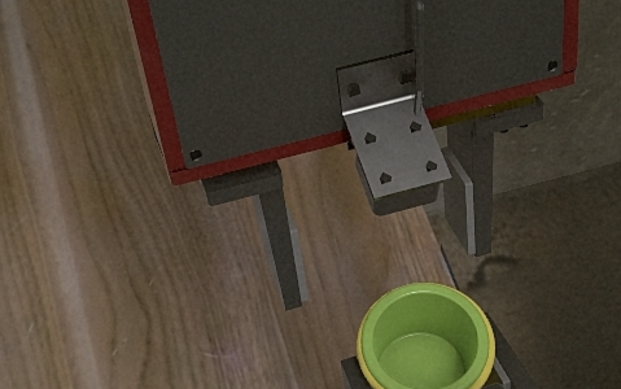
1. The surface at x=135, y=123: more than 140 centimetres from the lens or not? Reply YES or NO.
NO.
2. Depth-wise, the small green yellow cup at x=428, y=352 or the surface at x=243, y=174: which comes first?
The surface at x=243, y=174.
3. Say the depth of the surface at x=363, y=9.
38.5 centimetres.
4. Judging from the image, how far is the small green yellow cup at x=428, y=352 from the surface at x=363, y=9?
17.7 centimetres.
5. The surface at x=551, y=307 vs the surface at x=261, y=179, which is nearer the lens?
The surface at x=261, y=179.
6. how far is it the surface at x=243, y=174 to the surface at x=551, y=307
129.7 centimetres.
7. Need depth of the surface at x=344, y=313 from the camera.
69.8 centimetres.
